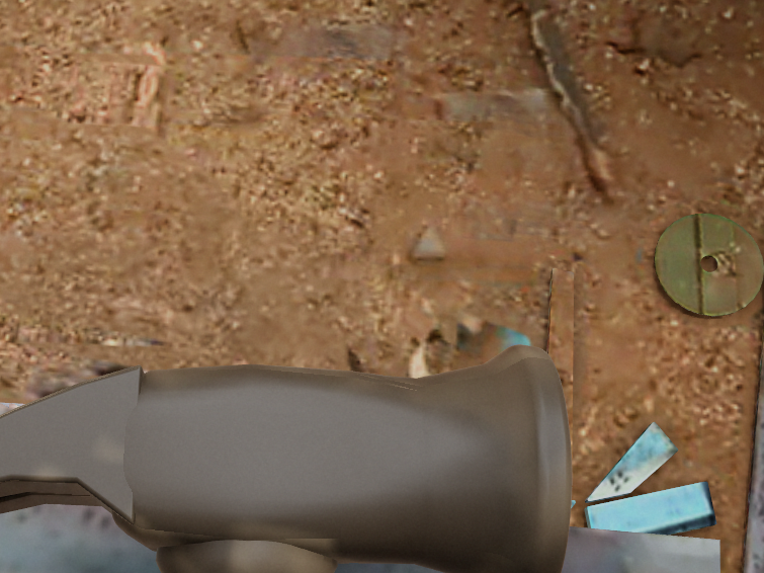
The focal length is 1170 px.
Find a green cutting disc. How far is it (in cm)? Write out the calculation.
Location: (683, 249)
Opposite edges: (669, 225), (748, 304)
Size in pixels = √((748 − 669)² + (304 − 225)²) = 112 px
Actual size ≈ 6.4 cm
Depth = focal length × actual size ÷ size in pixels = 1170 × 6.4 ÷ 112 = 66.9 cm
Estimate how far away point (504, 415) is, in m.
0.135
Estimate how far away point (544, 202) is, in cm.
70.3
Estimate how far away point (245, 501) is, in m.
0.132
